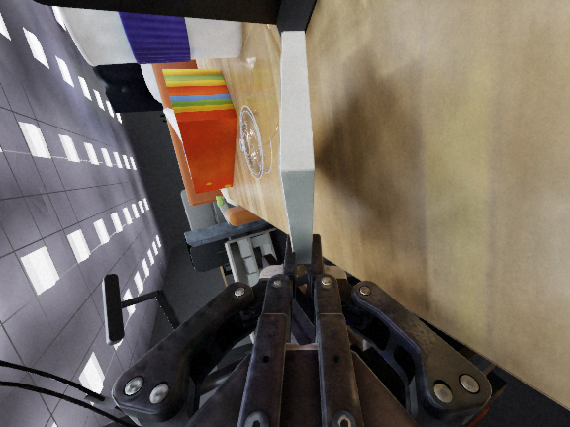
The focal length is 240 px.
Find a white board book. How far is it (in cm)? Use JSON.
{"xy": [293, 194], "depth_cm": 8.6}
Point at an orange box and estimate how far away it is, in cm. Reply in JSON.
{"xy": [208, 118], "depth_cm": 38.3}
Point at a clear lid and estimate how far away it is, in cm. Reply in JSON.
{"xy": [254, 143], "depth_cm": 29.2}
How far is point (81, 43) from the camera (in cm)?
22.1
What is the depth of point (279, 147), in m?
0.08
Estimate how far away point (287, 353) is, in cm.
9.1
